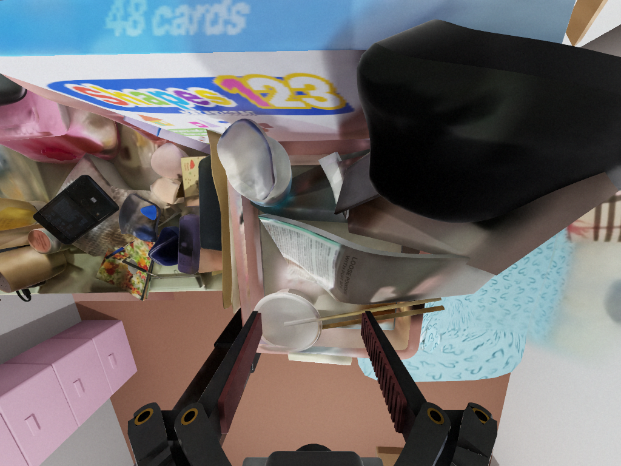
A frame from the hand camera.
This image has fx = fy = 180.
The grey printed packaging at <416, 276> or the brownish-grey packaging at <498, 235>: which one is farther away from the camera?
Answer: The grey printed packaging.
which one is more distant the translucent tub at <300, 335> or the bubble wrap sheet at <96, 243>
Answer: The bubble wrap sheet.
Checking: how far is the spot at <293, 125> from my camera right now (cm)? Round it. Spell it out.
Answer: Sixteen centimetres.
What depth would a depth sensor at the camera report for the spot at <41, 229> (cm)? Round it. Spell it out.
Answer: Thirty-four centimetres.
Compute the depth of the spot at <446, 437> in camera coordinates. (in cm) Round it. Spell it out.
Answer: Seven centimetres.
Check if the spot at <513, 145> is closer to camera than the spot at <296, 113>. Answer yes or no.
Answer: Yes.
